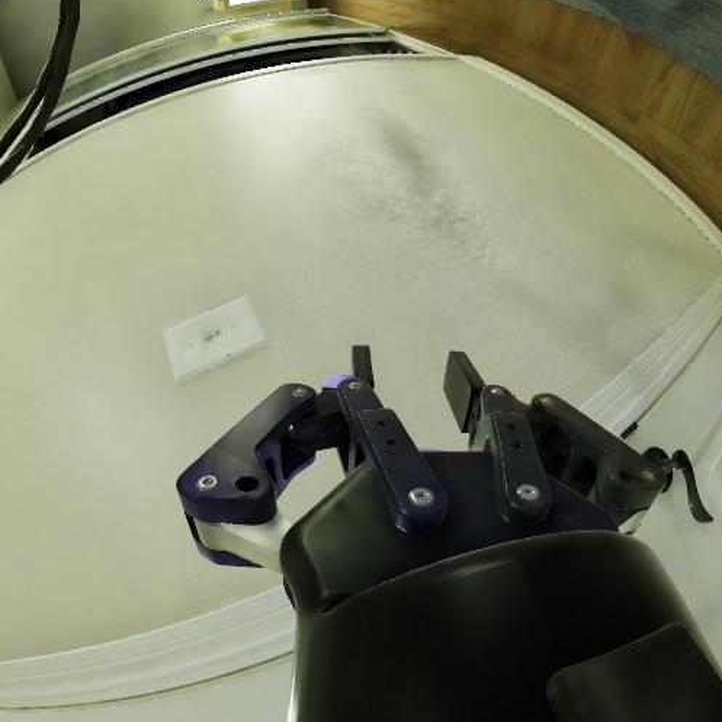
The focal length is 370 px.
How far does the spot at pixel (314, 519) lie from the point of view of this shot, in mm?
74

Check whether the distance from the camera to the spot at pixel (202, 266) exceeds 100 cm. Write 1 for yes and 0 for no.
0

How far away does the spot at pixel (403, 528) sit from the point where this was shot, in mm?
71

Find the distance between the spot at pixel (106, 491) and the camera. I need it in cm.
33.3

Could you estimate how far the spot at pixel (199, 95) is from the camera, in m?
0.877

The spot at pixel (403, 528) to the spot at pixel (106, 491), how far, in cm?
41.2

